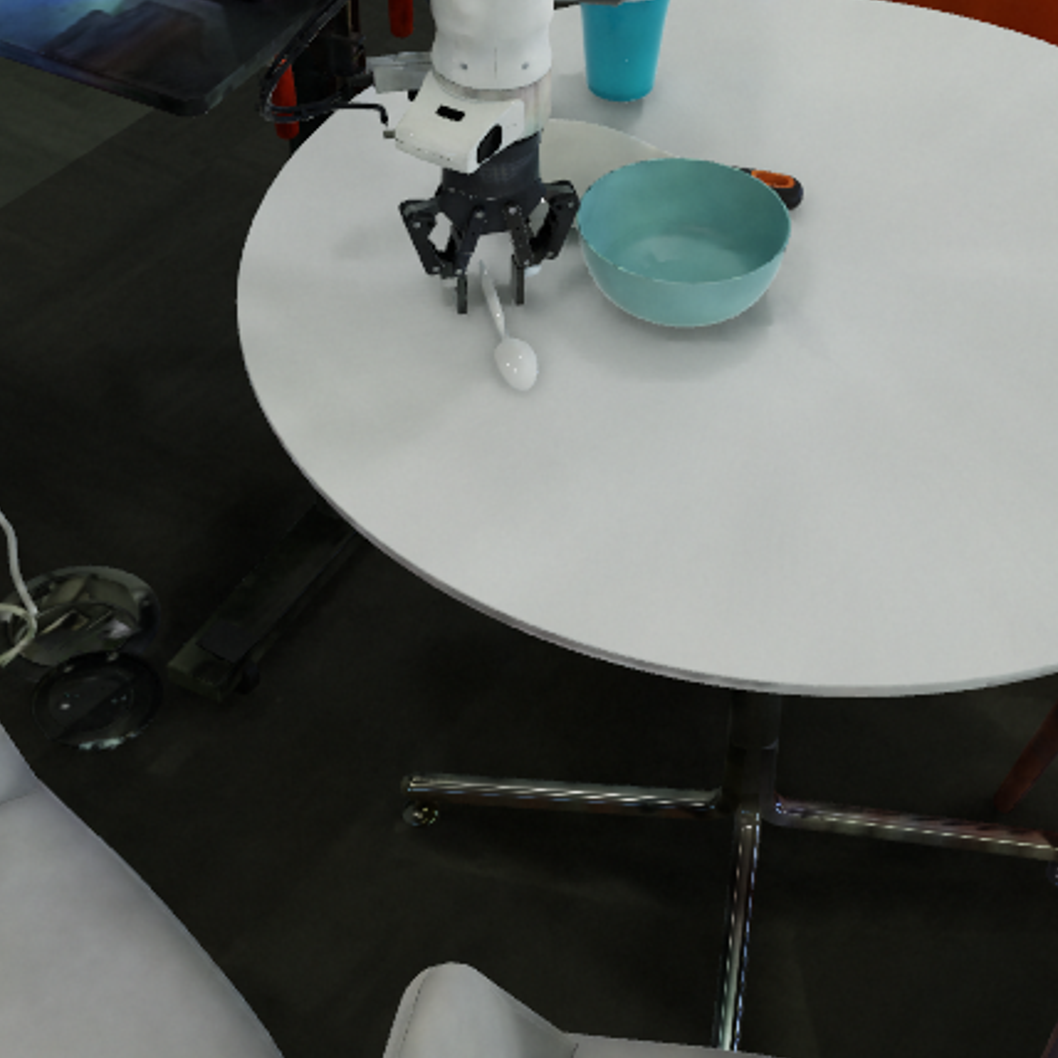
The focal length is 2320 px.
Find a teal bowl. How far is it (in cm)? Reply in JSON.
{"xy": [629, 218], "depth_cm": 190.4}
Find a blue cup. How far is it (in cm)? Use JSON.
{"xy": [614, 48], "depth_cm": 204.4}
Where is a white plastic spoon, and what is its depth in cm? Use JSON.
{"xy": [512, 362], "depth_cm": 176.0}
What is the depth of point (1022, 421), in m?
1.77
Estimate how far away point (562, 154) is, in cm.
195.5
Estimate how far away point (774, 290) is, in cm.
188.2
